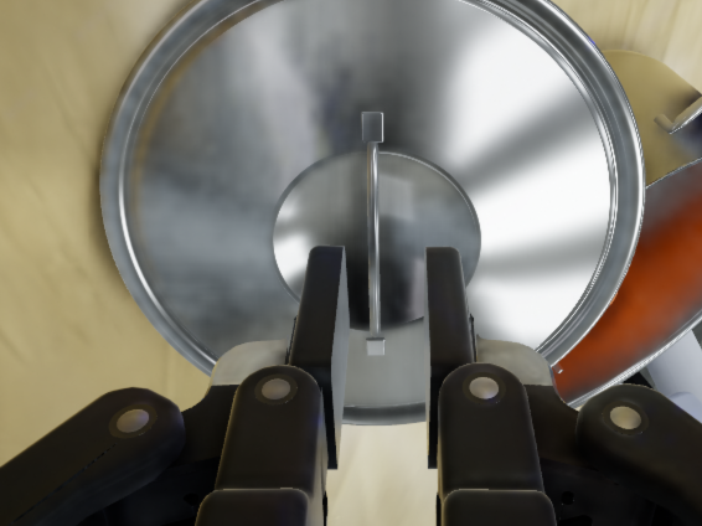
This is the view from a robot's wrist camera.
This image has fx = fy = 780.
Pixel (376, 31) is at a depth of 15.1 cm.
Counting only the direction the gripper points, pixel (269, 299) is ahead of the jaw tips by 1.7 cm.
The approach-axis offset between the TCP and pixel (563, 346) is 2.5 cm.
